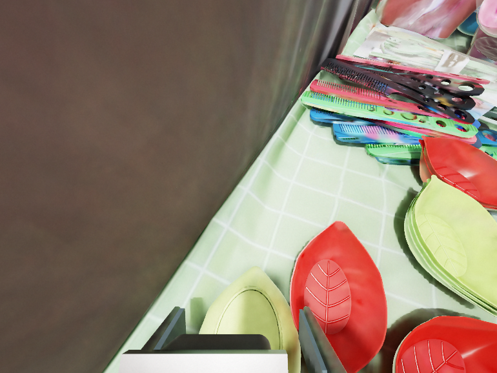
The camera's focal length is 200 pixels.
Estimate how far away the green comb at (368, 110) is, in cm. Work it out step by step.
Real span ≈ 20.6 cm
Edge pixels: (301, 97), (476, 132)
Span in pixels = sqrt((476 - 301)^2 + (132 - 97)^2) = 178 px
Distance from the camera = focal length * real span / span in pixels = 200 * 20.6 / 178 = 23.1 cm
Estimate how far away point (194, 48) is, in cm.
8.7
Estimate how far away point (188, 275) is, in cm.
15.0
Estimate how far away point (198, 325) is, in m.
0.154
